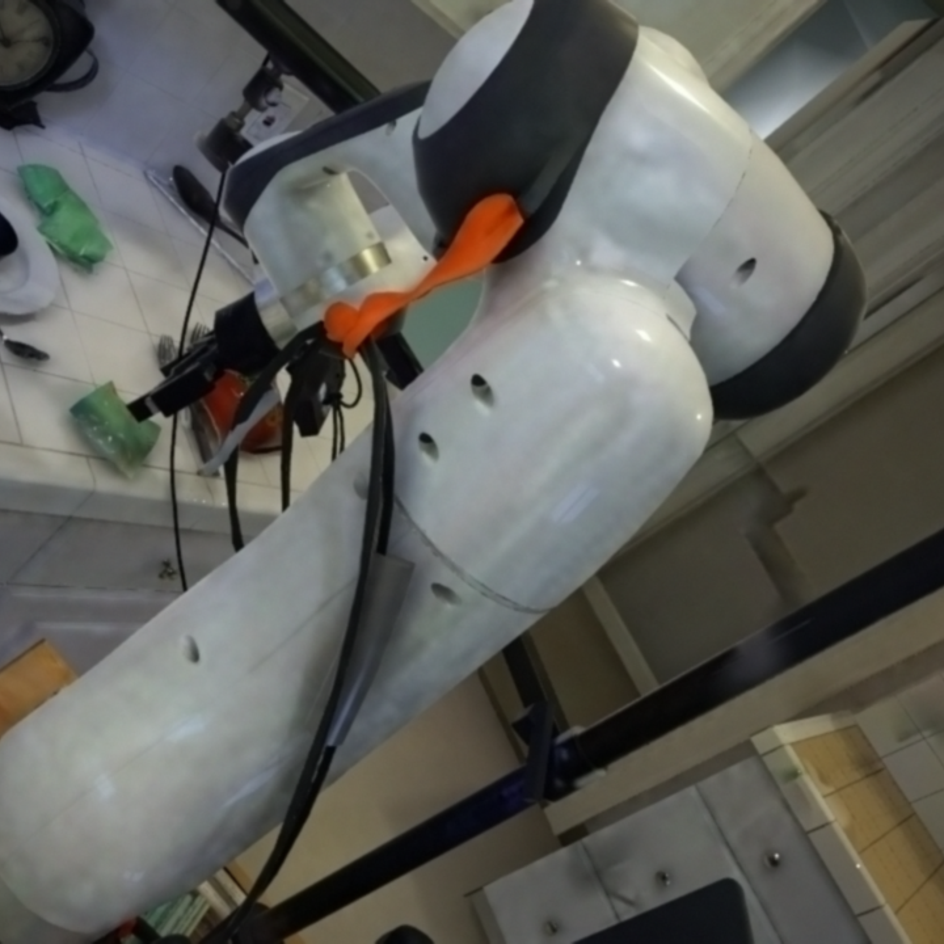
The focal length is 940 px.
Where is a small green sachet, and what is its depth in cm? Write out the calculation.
Pixel: (102, 411)
Edges: (85, 396), (146, 455)
Size in pixels = √((146 − 85)² + (455 − 396)²) = 85 px
Real size ≈ 8.8 cm
Distance from the camera = focal length × real size ÷ size in pixels = 940 × 8.8 ÷ 85 = 97.3 cm
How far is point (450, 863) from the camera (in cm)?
239.5
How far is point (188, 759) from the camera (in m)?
0.386
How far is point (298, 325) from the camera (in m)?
0.771
